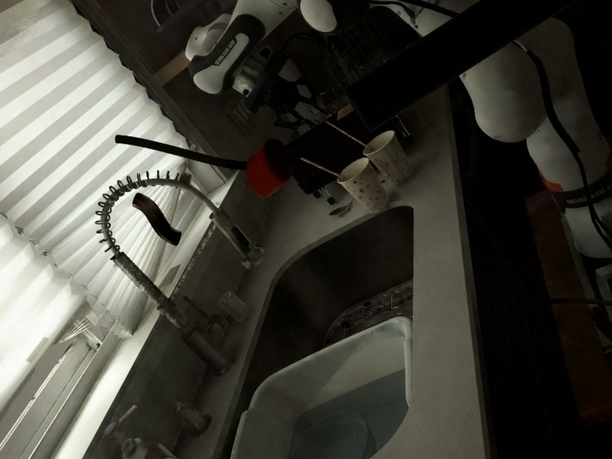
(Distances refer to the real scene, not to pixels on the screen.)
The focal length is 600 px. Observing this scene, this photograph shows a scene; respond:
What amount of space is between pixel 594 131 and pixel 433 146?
566mm

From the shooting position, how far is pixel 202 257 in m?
1.514

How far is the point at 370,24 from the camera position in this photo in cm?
241.9

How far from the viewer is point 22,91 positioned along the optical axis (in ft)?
4.248

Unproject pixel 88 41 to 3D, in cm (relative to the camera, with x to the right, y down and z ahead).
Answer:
(-56.1, -48.3, 155.5)

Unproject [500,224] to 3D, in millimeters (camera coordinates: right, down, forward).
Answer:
(509, -14, 1584)

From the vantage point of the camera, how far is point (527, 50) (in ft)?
2.583

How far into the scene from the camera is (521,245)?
1721mm

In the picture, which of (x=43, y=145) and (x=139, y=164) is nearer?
(x=43, y=145)

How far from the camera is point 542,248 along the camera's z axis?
4.017 feet

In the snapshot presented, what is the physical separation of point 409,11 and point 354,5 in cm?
8.6

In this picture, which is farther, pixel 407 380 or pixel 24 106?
pixel 24 106

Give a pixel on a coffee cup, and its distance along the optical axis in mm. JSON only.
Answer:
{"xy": [373, 193], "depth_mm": 1376}

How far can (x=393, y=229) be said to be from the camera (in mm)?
1447

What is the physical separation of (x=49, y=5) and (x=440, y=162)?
1034 mm

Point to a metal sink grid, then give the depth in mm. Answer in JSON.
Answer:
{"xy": [347, 324], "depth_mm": 1534}

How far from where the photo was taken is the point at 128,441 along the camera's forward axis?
0.937 m

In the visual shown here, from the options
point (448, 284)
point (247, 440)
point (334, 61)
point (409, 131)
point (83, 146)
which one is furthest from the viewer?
point (334, 61)

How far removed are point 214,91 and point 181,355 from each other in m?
0.565

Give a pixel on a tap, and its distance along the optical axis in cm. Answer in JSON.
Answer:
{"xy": [244, 243], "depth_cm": 112.3}

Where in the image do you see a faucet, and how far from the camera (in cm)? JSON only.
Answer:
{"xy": [218, 362], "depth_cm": 125.1}
